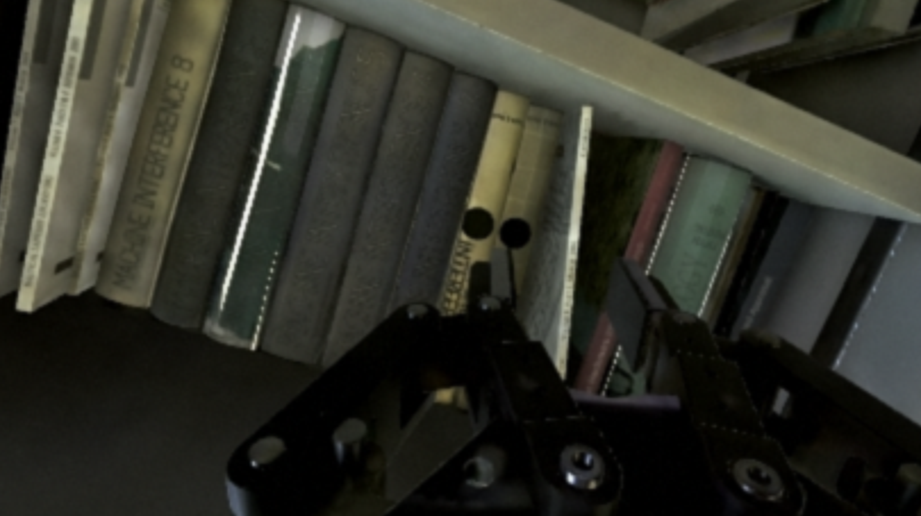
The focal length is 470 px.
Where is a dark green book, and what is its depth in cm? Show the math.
Pixel: (262, 232)
Edge pixels: (230, 345), (319, 11)
Size in pixels = sqrt((319 - 230)**2 + (345 - 11)**2) = 346 px
True size ~ 25.4 cm
Distance from the camera = focal length * true size / size in pixels = 470 * 25.4 / 346 = 34.5 cm
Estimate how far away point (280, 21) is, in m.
0.328
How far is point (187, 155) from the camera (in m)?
0.342
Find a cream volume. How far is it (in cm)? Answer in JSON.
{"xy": [171, 114], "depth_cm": 33.3}
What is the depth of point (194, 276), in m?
0.350
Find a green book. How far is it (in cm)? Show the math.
Pixel: (719, 192)
Edge pixels: (659, 219), (727, 244)
Size in pixels = sqrt((727 - 659)**2 + (244 - 219)**2) = 72 px
True size ~ 4.6 cm
Distance from the camera = focal length * true size / size in pixels = 470 * 4.6 / 72 = 30.0 cm
